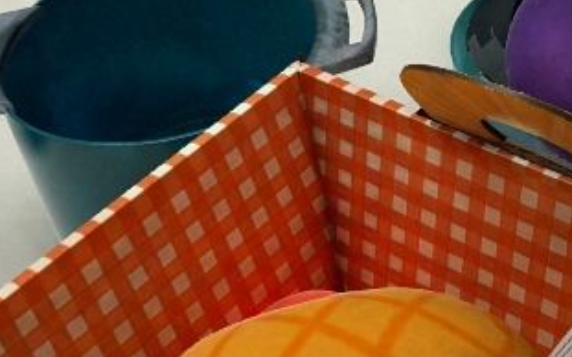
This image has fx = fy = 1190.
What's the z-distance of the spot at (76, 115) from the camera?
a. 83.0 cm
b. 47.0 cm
b.

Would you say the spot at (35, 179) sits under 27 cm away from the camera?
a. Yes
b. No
b.

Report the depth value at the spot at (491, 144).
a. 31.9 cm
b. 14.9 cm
a.

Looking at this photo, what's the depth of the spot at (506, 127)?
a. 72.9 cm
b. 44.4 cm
b.

